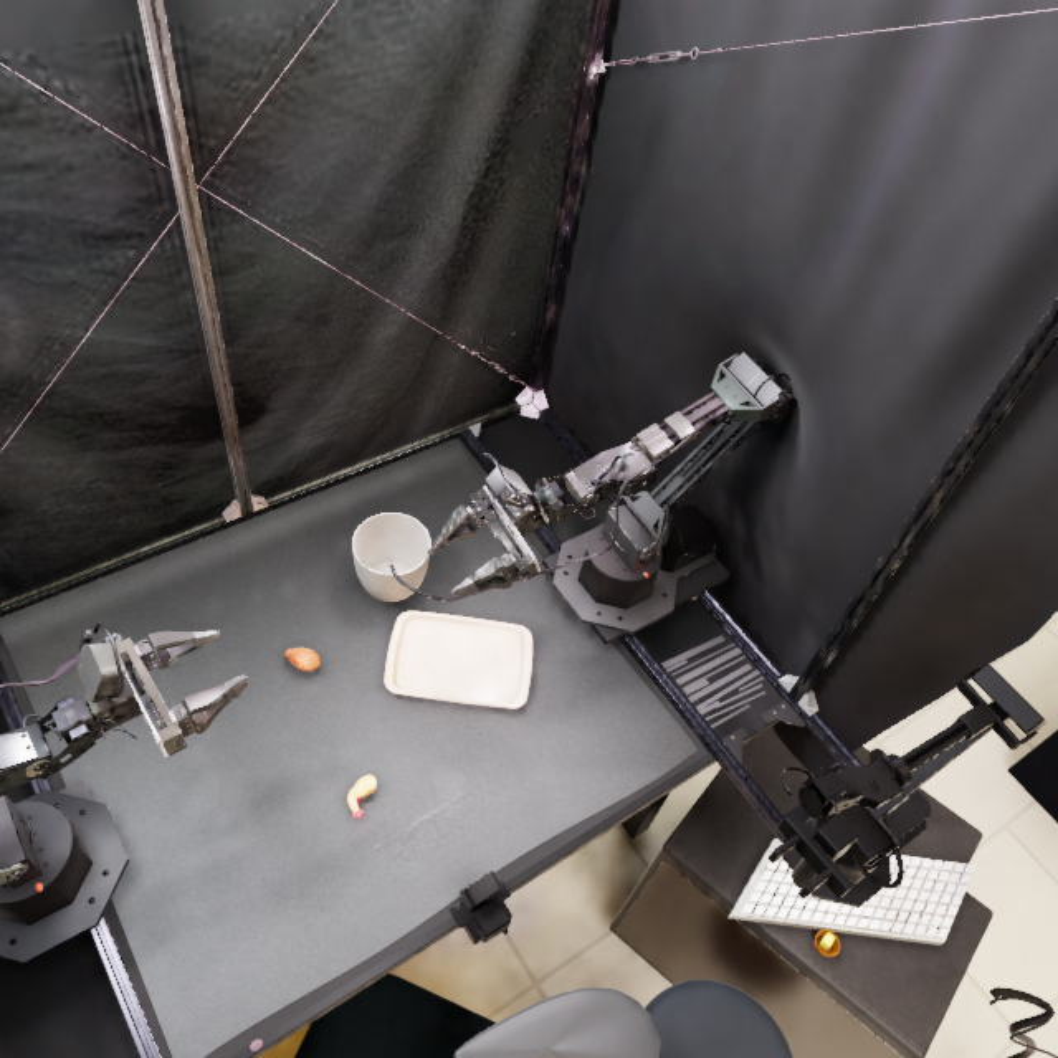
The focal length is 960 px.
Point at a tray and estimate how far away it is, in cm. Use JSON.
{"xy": [442, 647], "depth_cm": 152.3}
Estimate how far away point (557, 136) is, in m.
1.430
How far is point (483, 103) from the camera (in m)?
1.310
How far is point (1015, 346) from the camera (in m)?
1.016
